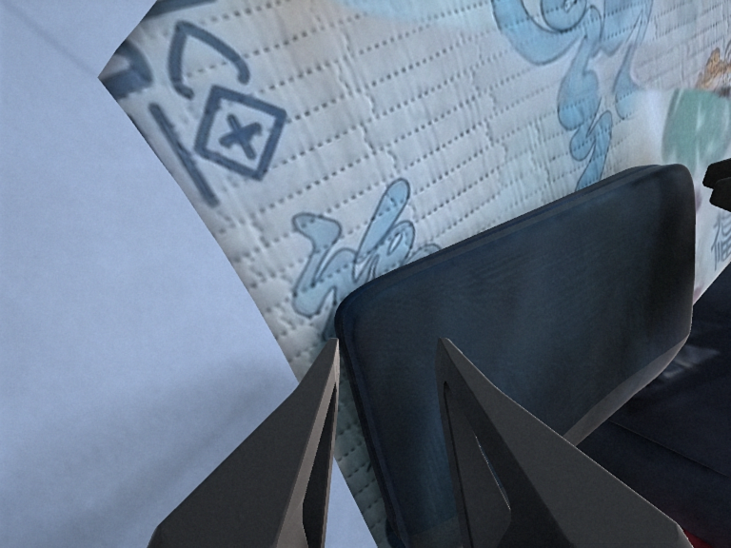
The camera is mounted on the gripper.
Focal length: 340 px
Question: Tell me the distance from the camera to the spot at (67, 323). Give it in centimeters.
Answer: Roughly 10.7 cm

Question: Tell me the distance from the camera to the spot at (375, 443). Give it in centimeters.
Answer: Roughly 16.2 cm

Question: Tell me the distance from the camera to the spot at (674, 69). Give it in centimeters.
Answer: Roughly 24.4 cm

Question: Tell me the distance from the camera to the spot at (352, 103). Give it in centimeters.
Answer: Roughly 13.9 cm

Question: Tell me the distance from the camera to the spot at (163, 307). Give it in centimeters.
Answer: Roughly 11.8 cm

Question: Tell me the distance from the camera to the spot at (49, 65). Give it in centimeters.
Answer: Roughly 9.3 cm

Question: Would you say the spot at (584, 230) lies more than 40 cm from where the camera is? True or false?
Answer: False

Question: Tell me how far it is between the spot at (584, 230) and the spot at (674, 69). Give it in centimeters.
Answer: Roughly 16.8 cm

